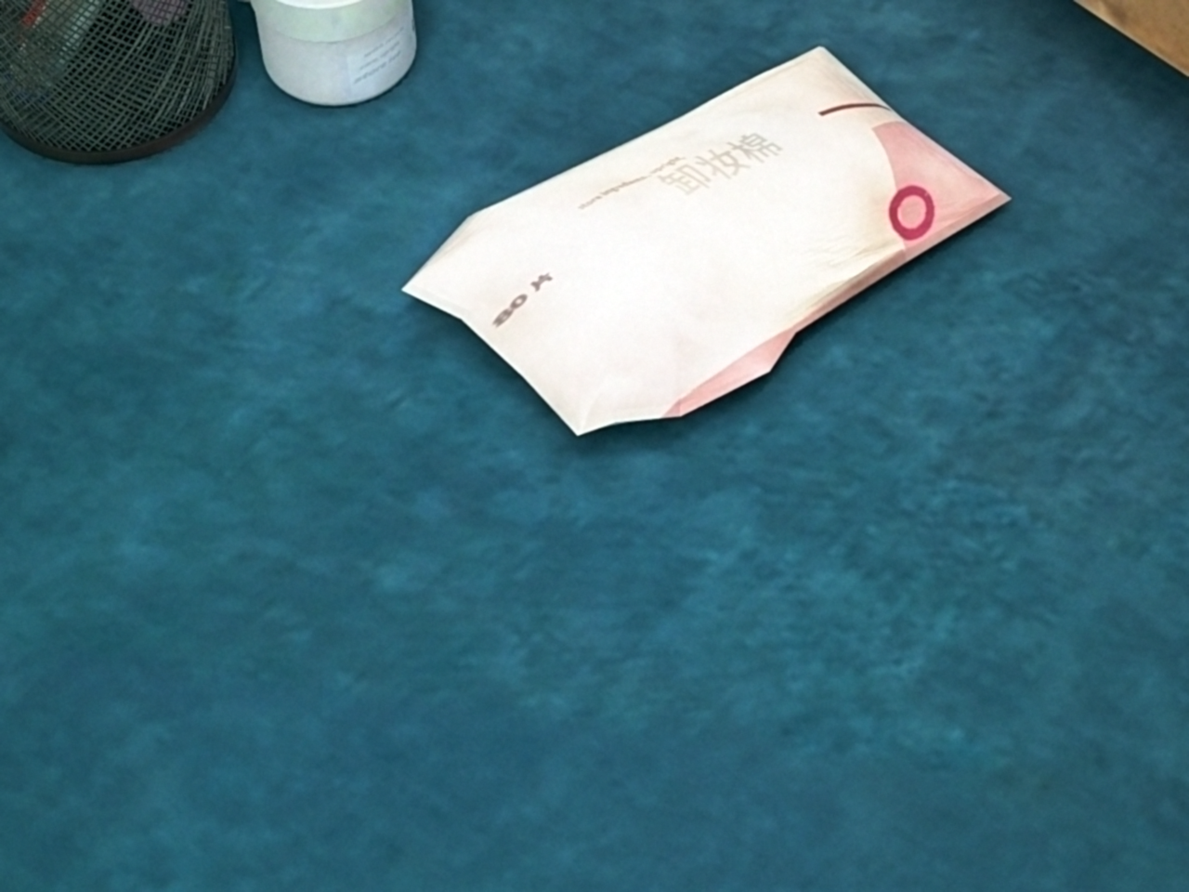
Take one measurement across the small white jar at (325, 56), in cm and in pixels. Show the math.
Physical size ≈ 5.0 cm
Endpoints: (263, 62), (416, 49)
Size in pixels = √((416 − 263)² + (62 − 49)²) = 154 px
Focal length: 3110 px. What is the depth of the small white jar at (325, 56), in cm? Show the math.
Depth = focal length × physical size ÷ size in pixels = 3110 × 5.0 ÷ 154 = 101.0 cm
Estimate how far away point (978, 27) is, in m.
1.024
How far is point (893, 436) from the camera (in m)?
0.920
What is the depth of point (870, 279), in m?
0.938
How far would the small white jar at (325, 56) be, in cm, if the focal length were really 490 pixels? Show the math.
Depth = focal length × physical size ÷ size in pixels = 490 × 5.0 ÷ 154 = 15.9 cm
